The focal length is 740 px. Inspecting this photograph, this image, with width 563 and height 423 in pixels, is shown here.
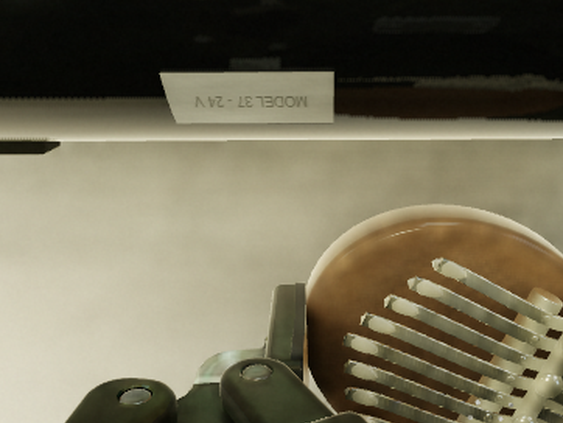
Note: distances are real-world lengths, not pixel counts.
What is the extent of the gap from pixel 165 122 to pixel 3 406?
0.140 metres

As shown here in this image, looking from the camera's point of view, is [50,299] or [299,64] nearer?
[299,64]

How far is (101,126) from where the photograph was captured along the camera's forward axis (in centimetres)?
14.3

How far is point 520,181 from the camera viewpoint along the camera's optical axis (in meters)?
0.205

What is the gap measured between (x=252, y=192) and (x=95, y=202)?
4.5 centimetres

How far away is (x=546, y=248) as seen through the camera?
0.465 feet

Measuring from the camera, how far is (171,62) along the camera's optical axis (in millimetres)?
125

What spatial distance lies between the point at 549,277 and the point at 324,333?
4.6 centimetres

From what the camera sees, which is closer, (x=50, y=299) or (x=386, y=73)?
(x=386, y=73)

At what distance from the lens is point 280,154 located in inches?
8.13

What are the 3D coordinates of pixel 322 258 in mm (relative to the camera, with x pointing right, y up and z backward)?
(9, -10, -152)

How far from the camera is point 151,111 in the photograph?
0.448 feet

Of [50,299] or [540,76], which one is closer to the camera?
[540,76]

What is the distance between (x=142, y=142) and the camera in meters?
0.208

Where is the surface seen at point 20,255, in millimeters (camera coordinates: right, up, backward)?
(-76, -13, -220)

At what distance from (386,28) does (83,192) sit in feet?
0.402

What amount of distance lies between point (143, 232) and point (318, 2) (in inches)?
4.60

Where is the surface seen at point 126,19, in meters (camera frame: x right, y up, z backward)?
(-0.024, 0.030, -0.119)

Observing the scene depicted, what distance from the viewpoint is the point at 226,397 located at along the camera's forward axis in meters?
0.113

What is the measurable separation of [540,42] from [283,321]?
0.067 meters

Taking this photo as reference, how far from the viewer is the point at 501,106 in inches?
5.17
